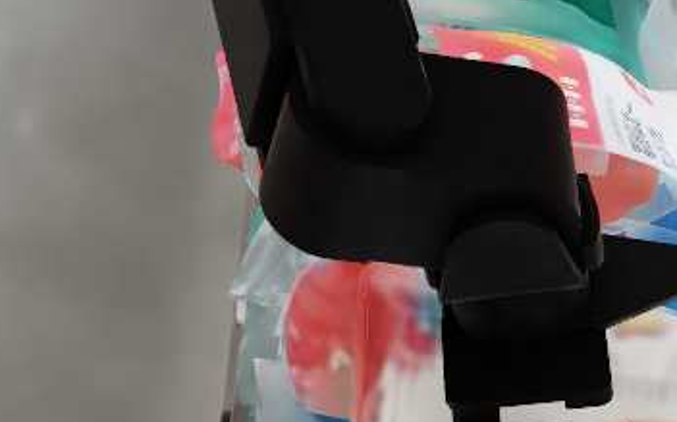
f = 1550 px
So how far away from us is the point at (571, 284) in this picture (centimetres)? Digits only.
59

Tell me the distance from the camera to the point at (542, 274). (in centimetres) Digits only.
58

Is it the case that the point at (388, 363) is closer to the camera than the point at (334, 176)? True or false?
false

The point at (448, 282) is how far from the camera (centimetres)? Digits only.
58

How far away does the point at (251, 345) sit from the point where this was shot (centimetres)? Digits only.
112

